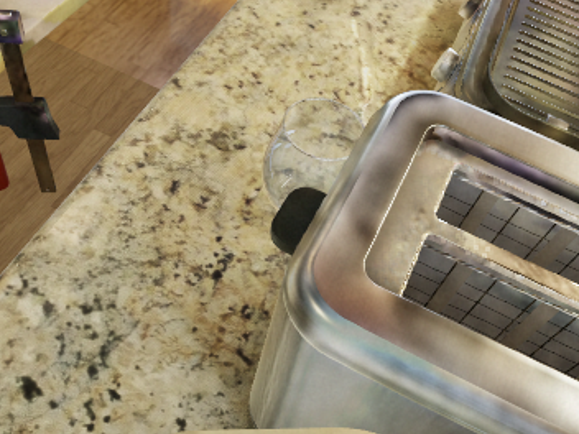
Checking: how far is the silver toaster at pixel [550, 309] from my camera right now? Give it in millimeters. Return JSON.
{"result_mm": 309}
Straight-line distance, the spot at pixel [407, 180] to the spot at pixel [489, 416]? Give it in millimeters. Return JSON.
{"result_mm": 134}
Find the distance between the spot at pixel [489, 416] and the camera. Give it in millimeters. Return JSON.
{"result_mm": 242}
